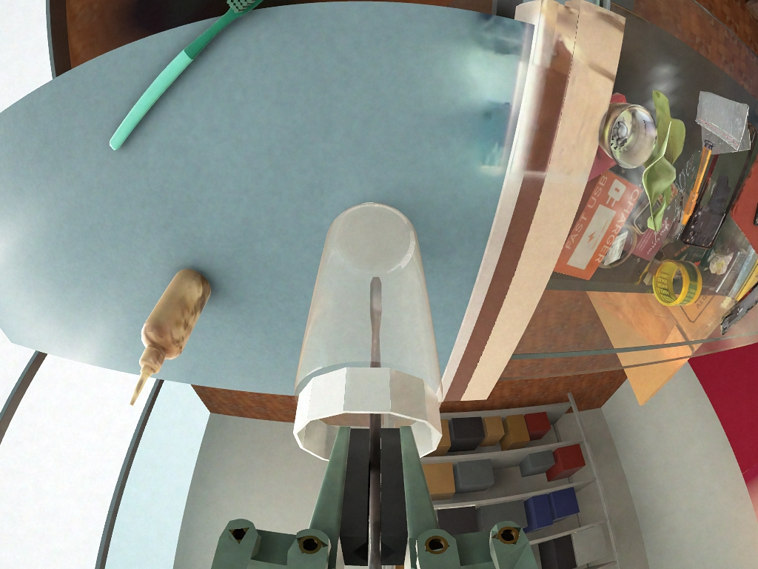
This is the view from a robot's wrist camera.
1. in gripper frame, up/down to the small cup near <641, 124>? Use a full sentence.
From the hand camera's perspective, the small cup near <641, 124> is offset from the gripper centerline by 16.7 centimetres up.
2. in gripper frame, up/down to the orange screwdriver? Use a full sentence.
From the hand camera's perspective, the orange screwdriver is offset from the gripper centerline by 10.9 centimetres up.
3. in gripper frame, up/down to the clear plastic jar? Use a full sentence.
From the hand camera's perspective, the clear plastic jar is offset from the gripper centerline by 4.9 centimetres up.
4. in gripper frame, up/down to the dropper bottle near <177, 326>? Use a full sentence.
From the hand camera's perspective, the dropper bottle near <177, 326> is offset from the gripper centerline by 0.7 centimetres up.
